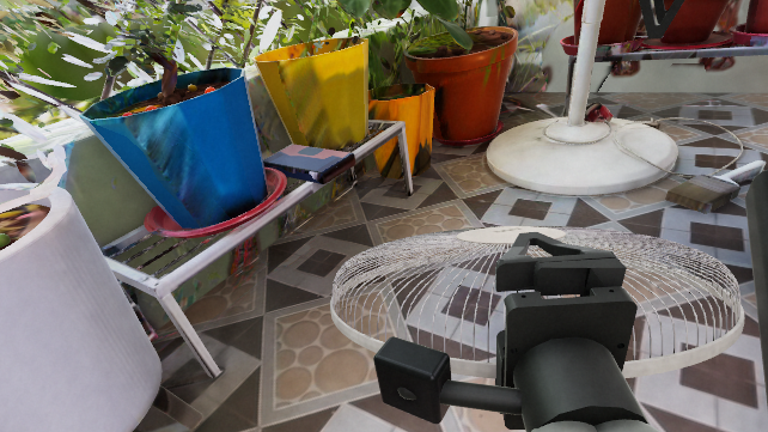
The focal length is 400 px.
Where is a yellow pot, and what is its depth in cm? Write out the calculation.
Location: (315, 90)
Opposite edges: (272, 102), (368, 89)
Size in pixels = √((368 − 272)² + (102 − 89)²) = 97 px
Physical size ≈ 17.3 cm
Depth = focal length × physical size ÷ size in pixels = 400 × 17.3 ÷ 97 = 71.3 cm
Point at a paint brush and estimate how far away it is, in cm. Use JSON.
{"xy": [706, 199], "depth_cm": 70.1}
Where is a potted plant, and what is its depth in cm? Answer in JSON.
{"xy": [439, 0], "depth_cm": 72.1}
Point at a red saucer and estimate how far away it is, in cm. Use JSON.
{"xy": [757, 42], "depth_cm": 88.1}
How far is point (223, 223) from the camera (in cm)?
53.2
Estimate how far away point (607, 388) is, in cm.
18.7
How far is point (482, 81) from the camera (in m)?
0.983
